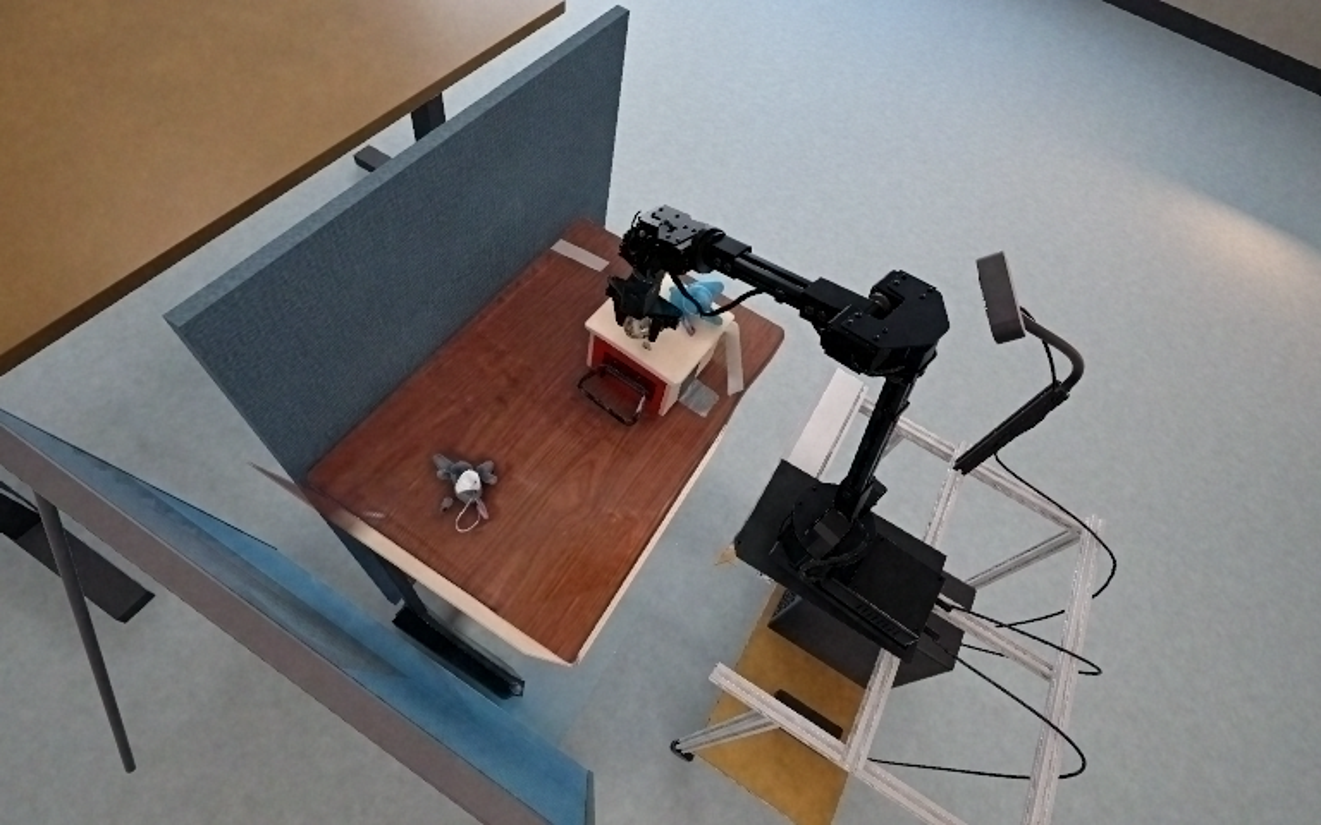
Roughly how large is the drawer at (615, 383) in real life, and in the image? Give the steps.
True size ≈ 11.3 cm
Endpoints: (591, 367), (658, 412)
Apparent size = √((658 - 591)² + (412 - 367)²) = 81 px
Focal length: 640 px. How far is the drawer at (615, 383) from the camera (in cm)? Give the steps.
Distance = focal length · true size / apparent size = 640 · 11.3 / 81 = 89.3 cm
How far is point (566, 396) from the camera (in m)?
0.898
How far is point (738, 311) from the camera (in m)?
1.030
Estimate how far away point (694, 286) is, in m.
0.841
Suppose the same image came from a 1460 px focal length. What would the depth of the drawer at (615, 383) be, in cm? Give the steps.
Distance = focal length · true size / apparent size = 1460 · 11.3 / 81 = 203.7 cm
